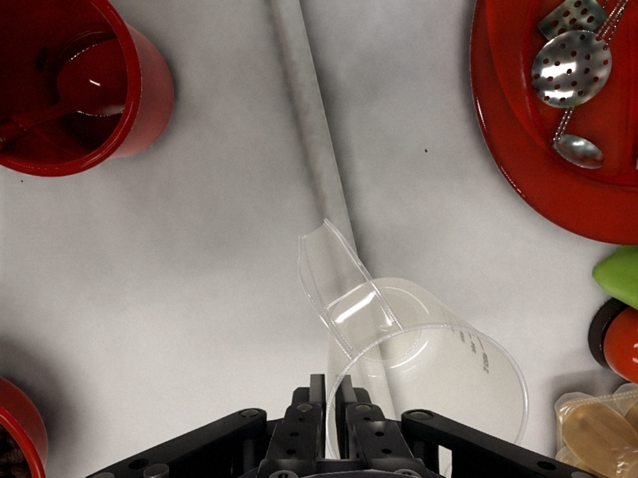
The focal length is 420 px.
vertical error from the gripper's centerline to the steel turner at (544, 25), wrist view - 206 mm up
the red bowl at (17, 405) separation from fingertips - 229 mm
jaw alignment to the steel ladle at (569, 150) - 164 mm right and 131 mm up
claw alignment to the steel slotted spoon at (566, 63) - 150 mm right and 181 mm up
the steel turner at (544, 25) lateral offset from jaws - 138 mm right
